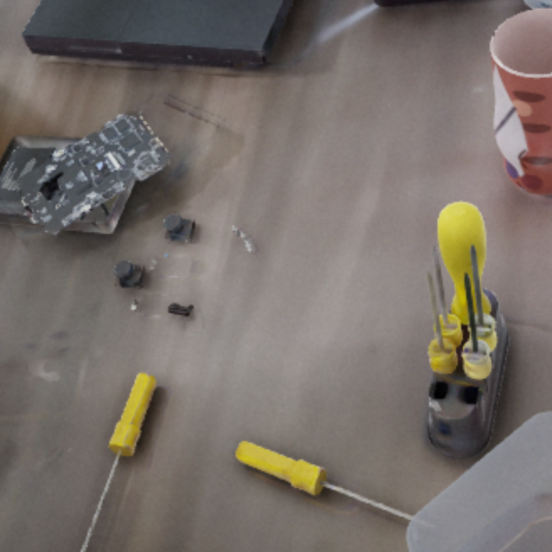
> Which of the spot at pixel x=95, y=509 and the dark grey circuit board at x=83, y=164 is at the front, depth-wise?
spot at pixel x=95, y=509
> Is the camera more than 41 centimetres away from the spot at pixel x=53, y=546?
Yes.
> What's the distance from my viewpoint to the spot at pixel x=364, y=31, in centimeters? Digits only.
89.0
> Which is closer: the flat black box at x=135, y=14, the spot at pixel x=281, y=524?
spot at pixel x=281, y=524
